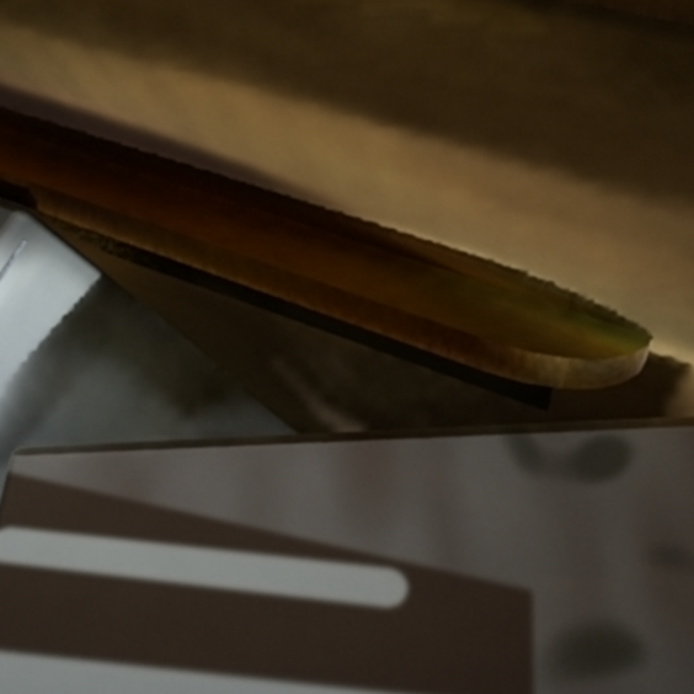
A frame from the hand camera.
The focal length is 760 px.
[request] What's the as-the-crow-flies distance from the spot at (x=147, y=365) to the spot at (x=101, y=205)? [mm] Use a full sentence.
[reply] The vector from the spot at (x=147, y=365) to the spot at (x=101, y=205) has a length of 38mm.
[request] Measure how far the spot at (x=405, y=329) and the spot at (x=115, y=540) are from each other. [mm] Use a full sentence.
[reply] The vector from the spot at (x=405, y=329) to the spot at (x=115, y=540) has a length of 34mm.
[request] At what distance from the camera does the spot at (x=147, y=365) appear? [mm] Use a full sentence.
[reply] From the look of it, the spot at (x=147, y=365) is 112mm from the camera.
[request] What distance separates the spot at (x=560, y=559) from the camera? [mm] Tell me briefly.
[reply] Measured from the camera, the spot at (x=560, y=559) is 68mm away.
[request] Please report the distance between the lens and the spot at (x=101, y=205). [mm] Use a full sentence.
[reply] The camera sees the spot at (x=101, y=205) at a depth of 78mm.
[request] Judging from the image, how far is the spot at (x=464, y=214) from the spot at (x=560, y=559)? [mm] Use a full sentence.
[reply] The 3D distance between the spot at (x=464, y=214) and the spot at (x=560, y=559) comes to 31mm.
